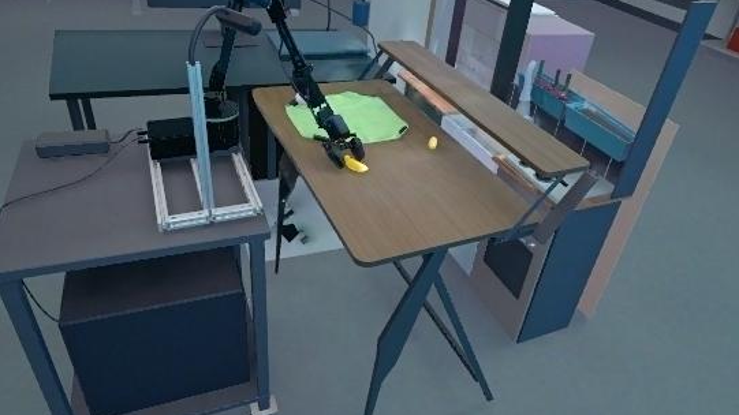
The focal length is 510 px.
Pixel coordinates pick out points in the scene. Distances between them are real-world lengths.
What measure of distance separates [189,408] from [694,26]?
5.000 ft

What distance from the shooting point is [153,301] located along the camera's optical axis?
1.113 m

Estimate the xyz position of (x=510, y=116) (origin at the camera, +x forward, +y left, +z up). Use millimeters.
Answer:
(1173, -327, 211)

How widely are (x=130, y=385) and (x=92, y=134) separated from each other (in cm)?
58.0

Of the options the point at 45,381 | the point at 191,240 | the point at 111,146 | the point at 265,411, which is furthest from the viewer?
the point at 265,411

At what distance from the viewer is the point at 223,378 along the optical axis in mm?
1307

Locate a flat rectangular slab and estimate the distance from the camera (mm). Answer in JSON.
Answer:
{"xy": [306, 44], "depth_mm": 2008}

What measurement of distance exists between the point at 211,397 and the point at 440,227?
751 mm

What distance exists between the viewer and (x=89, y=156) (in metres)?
1.181

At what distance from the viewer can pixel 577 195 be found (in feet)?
3.338

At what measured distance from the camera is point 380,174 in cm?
115.5

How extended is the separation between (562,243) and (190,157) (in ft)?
3.384

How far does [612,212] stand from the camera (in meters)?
1.486

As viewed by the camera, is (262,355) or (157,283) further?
(262,355)

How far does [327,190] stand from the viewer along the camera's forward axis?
108.2cm

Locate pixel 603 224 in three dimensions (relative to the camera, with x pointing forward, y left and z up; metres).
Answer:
(1.502, -0.697, -0.051)

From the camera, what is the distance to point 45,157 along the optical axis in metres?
1.158

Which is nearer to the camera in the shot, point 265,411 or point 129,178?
point 129,178
